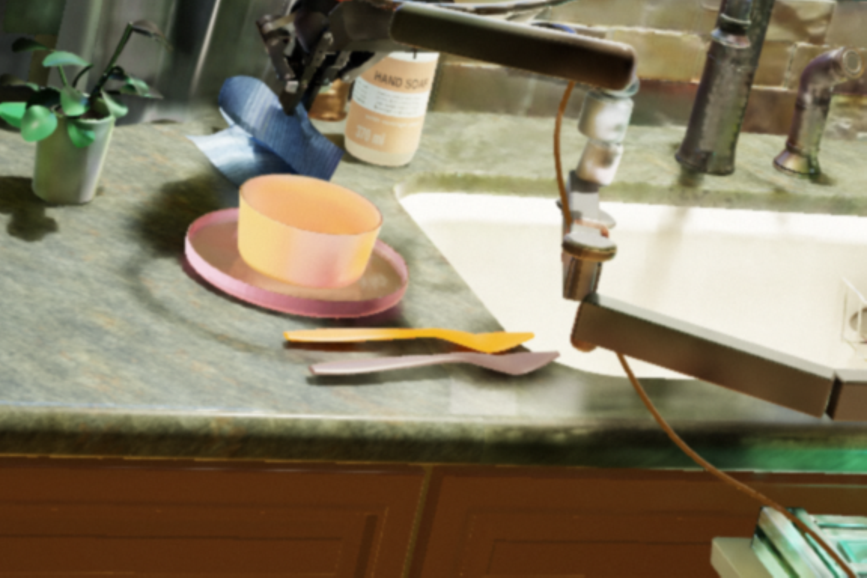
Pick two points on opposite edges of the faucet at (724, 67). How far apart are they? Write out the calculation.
True span ~ 4.9 cm
Edges: (704, 62), (755, 75)
Apparent span = sqrt((755 - 704)**2 + (75 - 62)**2) = 53 px
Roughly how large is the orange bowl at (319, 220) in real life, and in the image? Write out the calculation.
True span ~ 10.9 cm
Edges: (239, 218), (372, 245)
Apparent span = sqrt((372 - 239)**2 + (245 - 218)**2) = 136 px
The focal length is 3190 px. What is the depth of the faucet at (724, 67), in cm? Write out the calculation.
Depth = focal length * true span / apparent span = 3190 * 4.9 / 53 = 294.9 cm
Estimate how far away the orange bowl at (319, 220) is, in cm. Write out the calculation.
Depth = focal length * true span / apparent span = 3190 * 10.9 / 136 = 255.7 cm
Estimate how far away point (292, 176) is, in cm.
262.2
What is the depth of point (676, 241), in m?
2.966
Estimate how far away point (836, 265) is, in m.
3.034
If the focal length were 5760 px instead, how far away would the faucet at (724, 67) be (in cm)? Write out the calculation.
Depth = focal length * true span / apparent span = 5760 * 4.9 / 53 = 532.5 cm
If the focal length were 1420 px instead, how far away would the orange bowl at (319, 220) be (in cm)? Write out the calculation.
Depth = focal length * true span / apparent span = 1420 * 10.9 / 136 = 113.8 cm
